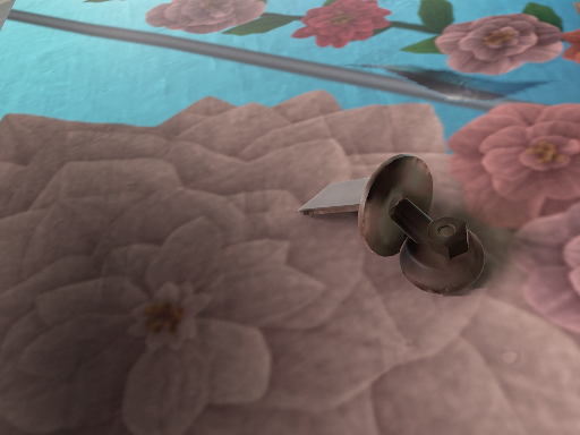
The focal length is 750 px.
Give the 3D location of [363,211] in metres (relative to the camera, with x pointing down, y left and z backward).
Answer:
(-0.002, -0.019, -0.192)

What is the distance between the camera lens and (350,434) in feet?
0.568

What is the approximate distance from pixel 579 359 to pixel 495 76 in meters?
0.120

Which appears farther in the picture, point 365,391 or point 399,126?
point 399,126

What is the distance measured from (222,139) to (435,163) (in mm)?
78

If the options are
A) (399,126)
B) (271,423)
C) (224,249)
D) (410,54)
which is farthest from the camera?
(410,54)

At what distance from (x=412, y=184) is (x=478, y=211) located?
0.086ft

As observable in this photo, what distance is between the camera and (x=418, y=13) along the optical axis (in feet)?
0.998

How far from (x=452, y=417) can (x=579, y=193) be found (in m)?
0.082

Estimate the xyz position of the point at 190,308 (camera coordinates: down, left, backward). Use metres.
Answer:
(0.026, 0.028, -0.212)

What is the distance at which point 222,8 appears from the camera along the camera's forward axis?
0.343 m

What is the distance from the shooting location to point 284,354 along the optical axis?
194 millimetres

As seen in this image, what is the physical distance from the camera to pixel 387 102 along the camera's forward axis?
0.866 ft

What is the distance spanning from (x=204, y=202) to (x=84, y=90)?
103 millimetres

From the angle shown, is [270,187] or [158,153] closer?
[270,187]

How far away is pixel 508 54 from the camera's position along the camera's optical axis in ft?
0.886

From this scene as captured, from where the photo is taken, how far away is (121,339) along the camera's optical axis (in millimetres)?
209

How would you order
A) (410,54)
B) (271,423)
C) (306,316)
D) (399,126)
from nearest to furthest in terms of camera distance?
(271,423) → (306,316) → (399,126) → (410,54)

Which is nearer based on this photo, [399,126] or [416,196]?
[416,196]

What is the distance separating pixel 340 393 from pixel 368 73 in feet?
0.457

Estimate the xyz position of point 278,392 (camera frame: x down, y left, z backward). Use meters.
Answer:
(0.044, 0.003, -0.186)

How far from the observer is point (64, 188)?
0.875 ft

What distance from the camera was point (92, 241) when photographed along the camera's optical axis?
0.242 m
